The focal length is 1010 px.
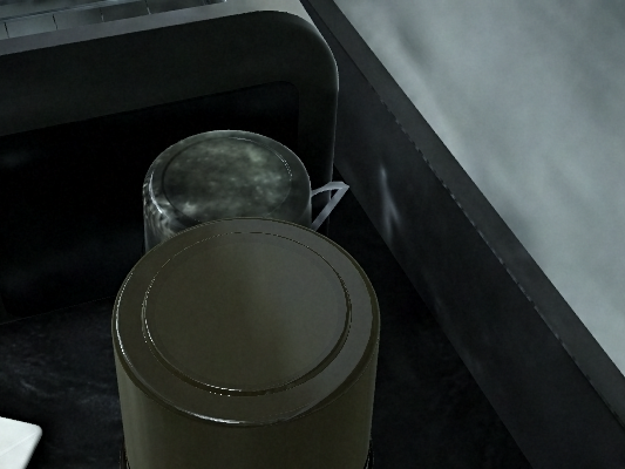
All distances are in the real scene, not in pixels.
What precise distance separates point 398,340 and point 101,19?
10.41 inches

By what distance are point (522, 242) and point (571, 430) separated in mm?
105

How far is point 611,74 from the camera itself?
44.3 cm

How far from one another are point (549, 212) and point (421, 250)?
0.438 ft

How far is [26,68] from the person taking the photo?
0.511 metres

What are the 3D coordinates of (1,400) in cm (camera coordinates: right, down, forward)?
(-18.2, 9.7, 59.7)

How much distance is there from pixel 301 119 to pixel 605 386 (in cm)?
22.2

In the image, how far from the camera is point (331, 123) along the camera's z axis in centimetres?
59.7

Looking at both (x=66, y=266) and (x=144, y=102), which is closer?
(x=144, y=102)

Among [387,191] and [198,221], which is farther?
[387,191]

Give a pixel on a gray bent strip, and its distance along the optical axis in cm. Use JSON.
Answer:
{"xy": [338, 194], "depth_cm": 64.1}

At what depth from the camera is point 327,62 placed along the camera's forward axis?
56.8cm

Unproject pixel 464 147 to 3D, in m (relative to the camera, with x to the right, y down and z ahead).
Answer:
(0.089, -0.051, 0.589)

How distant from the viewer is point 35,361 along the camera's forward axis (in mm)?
617

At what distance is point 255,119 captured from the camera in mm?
566

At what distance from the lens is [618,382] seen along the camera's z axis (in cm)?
49.4

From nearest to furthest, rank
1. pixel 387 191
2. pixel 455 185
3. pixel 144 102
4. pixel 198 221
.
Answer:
pixel 198 221 → pixel 144 102 → pixel 455 185 → pixel 387 191

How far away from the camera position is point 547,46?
1.585 ft
